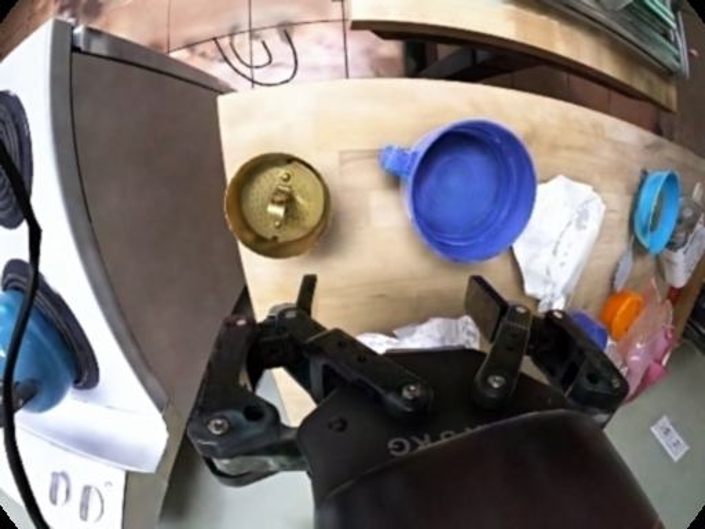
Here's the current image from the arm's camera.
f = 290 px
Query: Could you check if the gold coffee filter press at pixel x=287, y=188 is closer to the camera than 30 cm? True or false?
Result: True.
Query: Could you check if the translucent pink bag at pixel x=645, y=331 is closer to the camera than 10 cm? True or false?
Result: False.
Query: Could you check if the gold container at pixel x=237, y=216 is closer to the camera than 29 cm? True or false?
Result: True.
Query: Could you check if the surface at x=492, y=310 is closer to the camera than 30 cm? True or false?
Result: True.
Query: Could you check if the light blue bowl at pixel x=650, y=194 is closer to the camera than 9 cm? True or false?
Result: False.
